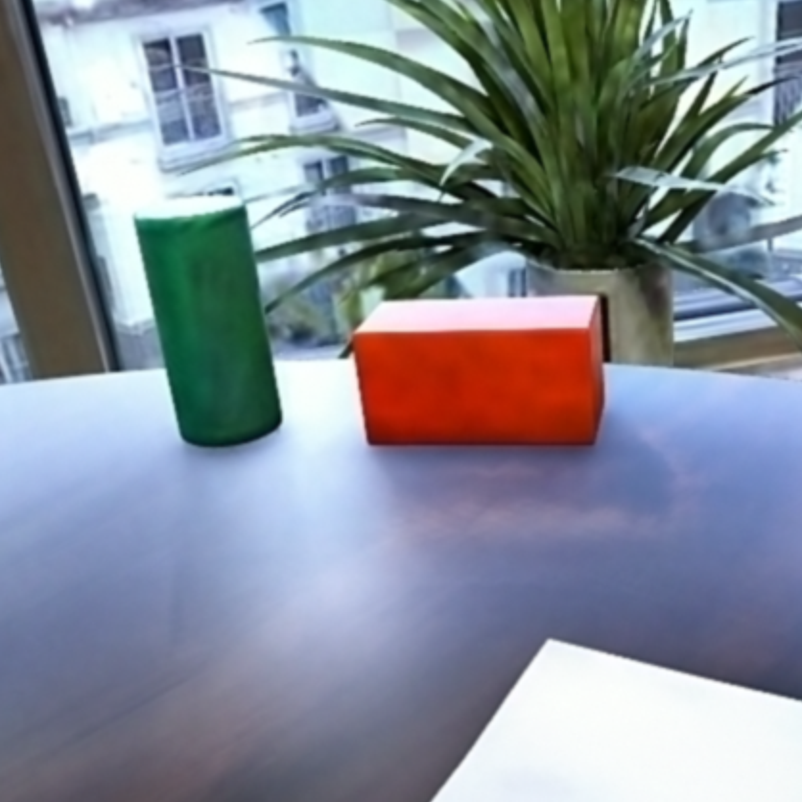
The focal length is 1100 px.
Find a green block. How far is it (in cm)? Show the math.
Position in the image: (198, 300)
Endpoints: (187, 197), (230, 445)
Apparent size = √((230 − 187)² + (445 − 197)²) = 252 px
True size ≈ 6.5 cm
Depth = focal length × true size ÷ apparent size = 1100 × 6.5 ÷ 252 = 28.4 cm
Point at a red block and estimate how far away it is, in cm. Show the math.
Position in the image: (467, 392)
Endpoints: (356, 370), (604, 370)
Apparent size = 604 − 356 = 248 px
True size ≈ 6.3 cm
Depth = focal length × true size ÷ apparent size = 1100 × 6.3 ÷ 248 = 27.9 cm
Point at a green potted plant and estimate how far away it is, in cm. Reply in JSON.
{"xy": [568, 104], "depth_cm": 64.2}
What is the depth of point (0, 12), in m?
0.647
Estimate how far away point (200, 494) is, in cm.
27.0
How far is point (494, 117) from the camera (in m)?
0.667
